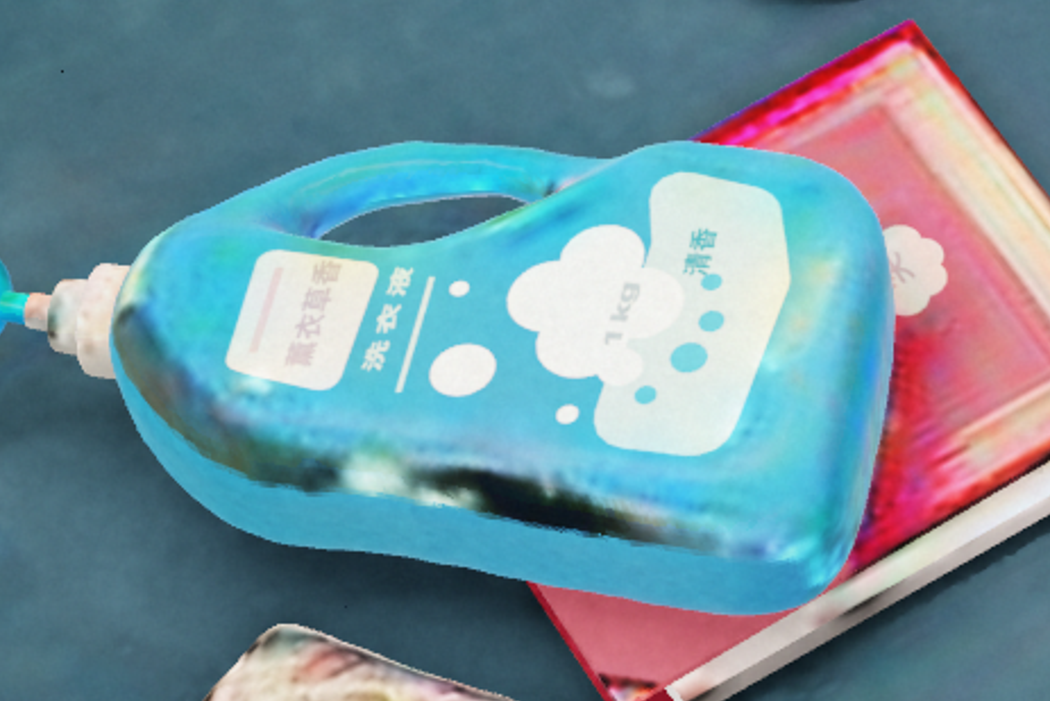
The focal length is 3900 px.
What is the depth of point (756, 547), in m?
1.083
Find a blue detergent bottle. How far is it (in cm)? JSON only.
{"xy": [670, 463], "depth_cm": 108.5}
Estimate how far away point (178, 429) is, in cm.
112.2
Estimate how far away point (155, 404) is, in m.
1.126
